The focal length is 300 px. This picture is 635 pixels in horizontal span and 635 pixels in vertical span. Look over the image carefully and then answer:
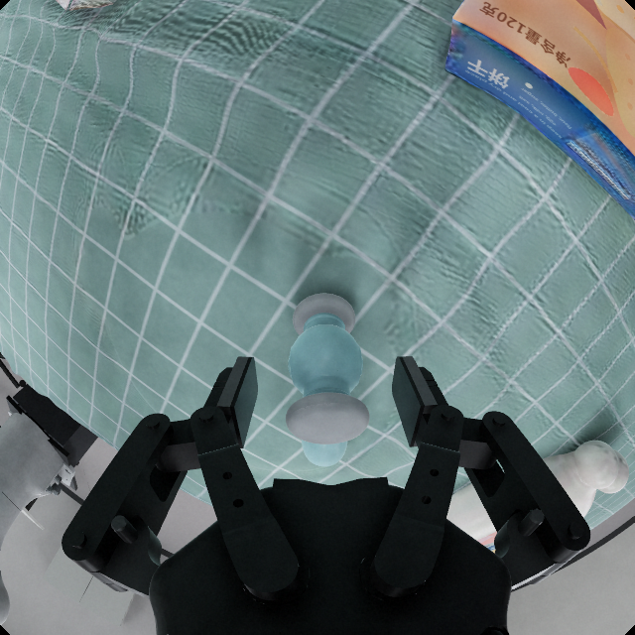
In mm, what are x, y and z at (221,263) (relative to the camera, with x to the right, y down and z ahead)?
(-56, -31, 170)

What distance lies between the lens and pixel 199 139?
0.136m

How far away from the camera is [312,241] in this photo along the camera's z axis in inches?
6.16

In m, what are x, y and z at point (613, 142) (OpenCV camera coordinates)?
(0.122, -0.072, 0.067)

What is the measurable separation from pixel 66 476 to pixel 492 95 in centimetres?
78.2

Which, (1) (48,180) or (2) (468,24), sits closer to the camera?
(2) (468,24)

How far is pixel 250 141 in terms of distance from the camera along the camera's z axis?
0.129 m

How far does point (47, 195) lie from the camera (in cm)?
16.1

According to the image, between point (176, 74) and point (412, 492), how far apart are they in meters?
0.195

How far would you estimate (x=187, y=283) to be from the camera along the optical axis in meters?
0.179

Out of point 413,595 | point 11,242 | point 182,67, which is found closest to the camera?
point 413,595

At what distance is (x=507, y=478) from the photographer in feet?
0.232

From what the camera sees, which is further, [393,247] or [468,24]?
[393,247]

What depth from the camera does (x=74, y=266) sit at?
18.6 cm

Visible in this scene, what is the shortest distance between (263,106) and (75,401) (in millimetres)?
352

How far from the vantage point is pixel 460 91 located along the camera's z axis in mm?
108

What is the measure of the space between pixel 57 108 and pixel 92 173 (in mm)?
75

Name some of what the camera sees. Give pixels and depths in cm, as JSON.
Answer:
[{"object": "blue toy hammer", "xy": [316, 362], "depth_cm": 12.6}]
